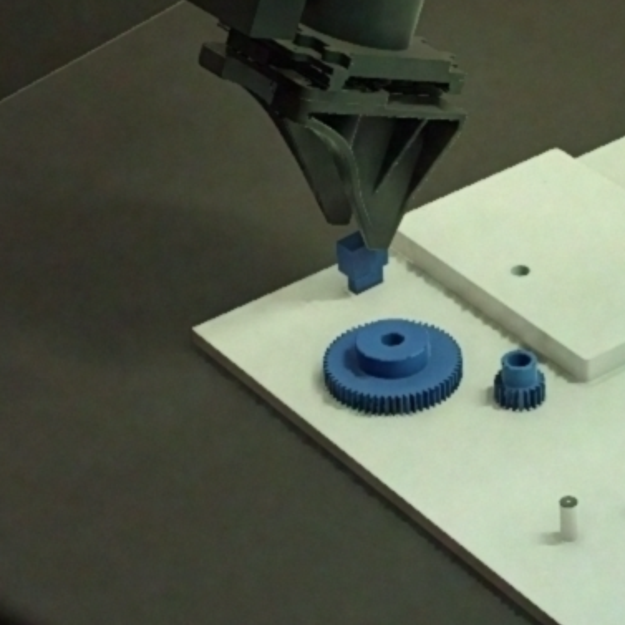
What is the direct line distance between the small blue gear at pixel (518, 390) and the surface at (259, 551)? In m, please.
0.14

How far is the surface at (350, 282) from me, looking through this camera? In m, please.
1.38

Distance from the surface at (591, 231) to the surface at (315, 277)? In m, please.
0.13

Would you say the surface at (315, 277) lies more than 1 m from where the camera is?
Yep.

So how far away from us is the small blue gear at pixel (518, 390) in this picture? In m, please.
1.29

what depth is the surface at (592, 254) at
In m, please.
1.37

